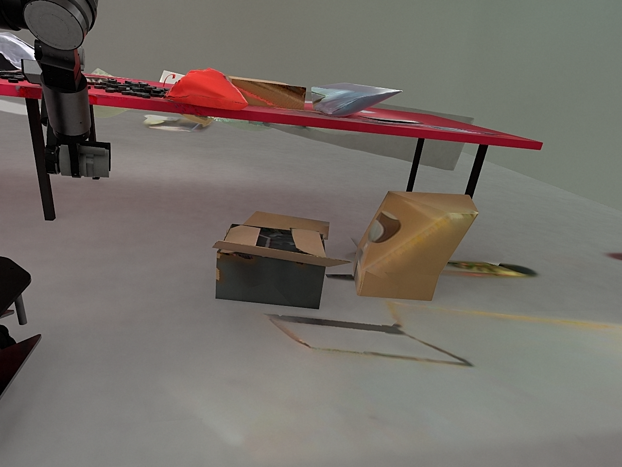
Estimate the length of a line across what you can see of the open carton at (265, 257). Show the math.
True span ≈ 49.0 cm
Edges: (216, 252), (337, 265)
Span in pixels = √((337 − 216)² + (265 − 252)²) = 122 px
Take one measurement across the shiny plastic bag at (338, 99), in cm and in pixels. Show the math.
True span ≈ 42.1 cm
Edges: (311, 99), (385, 99)
Span in pixels = 385 − 311 = 74 px
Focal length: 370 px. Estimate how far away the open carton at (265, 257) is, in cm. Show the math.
Distance from the camera = focal length × true span / span in pixels = 370 × 49.0 / 122 = 148.6 cm
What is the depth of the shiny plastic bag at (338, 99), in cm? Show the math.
Distance from the camera = focal length × true span / span in pixels = 370 × 42.1 / 74 = 210.5 cm
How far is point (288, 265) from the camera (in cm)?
153.7
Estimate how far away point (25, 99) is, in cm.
183.7
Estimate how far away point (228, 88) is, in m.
1.704
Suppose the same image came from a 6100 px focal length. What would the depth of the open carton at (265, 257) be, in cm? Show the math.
Distance from the camera = focal length × true span / span in pixels = 6100 × 49.0 / 122 = 2450.0 cm
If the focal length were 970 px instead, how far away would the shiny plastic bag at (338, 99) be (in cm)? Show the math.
Distance from the camera = focal length × true span / span in pixels = 970 × 42.1 / 74 = 551.9 cm
